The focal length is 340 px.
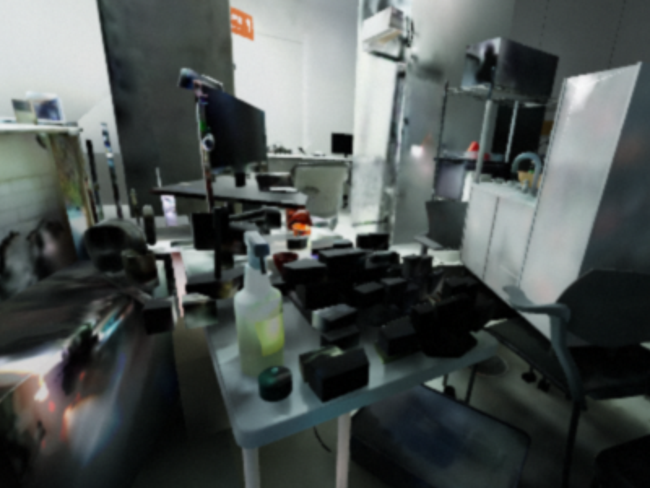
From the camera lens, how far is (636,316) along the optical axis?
796 millimetres

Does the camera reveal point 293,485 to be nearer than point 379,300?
No

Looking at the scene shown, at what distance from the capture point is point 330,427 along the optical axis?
129.5 cm

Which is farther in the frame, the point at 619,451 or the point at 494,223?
the point at 494,223

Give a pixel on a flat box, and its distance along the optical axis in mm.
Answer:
[465,464], 947 mm

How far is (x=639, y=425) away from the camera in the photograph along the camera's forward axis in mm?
1188

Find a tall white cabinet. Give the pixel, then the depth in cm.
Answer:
[618,218], 79.5 cm

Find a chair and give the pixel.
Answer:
(649, 318)

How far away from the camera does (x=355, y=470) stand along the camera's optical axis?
1.106m

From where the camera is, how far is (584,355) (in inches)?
38.87

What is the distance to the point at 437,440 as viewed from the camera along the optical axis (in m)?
1.040

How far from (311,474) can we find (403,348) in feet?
2.404

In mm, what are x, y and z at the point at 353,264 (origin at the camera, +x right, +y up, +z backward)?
(94, -64, -953)

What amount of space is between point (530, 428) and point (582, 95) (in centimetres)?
121.6

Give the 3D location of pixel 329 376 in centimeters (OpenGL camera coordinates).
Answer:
(1.6, -23.5, -59.1)

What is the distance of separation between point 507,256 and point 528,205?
219mm

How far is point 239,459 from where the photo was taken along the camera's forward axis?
1.186m

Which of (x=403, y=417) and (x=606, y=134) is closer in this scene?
(x=606, y=134)

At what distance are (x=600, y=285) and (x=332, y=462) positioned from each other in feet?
3.302

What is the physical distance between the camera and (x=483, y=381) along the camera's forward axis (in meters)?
1.499

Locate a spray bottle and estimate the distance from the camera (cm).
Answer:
(259, 345), 65.2 cm
